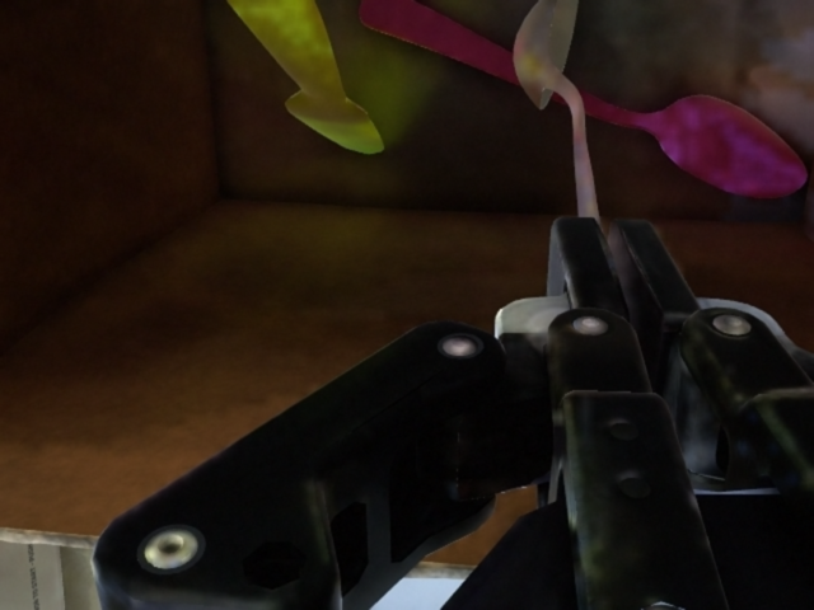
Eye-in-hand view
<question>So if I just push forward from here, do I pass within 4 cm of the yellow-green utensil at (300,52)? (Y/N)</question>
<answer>N</answer>
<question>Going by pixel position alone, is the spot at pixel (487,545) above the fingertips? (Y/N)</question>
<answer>N</answer>
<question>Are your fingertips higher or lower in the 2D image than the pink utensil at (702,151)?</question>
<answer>lower</answer>
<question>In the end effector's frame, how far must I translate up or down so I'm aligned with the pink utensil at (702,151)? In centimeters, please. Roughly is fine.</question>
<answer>down: 3</answer>
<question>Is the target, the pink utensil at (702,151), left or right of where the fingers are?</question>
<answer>right</answer>
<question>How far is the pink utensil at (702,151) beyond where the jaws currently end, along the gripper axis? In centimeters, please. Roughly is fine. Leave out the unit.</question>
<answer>14</answer>
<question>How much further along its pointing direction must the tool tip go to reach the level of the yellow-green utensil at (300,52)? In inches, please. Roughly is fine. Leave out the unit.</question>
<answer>3</answer>
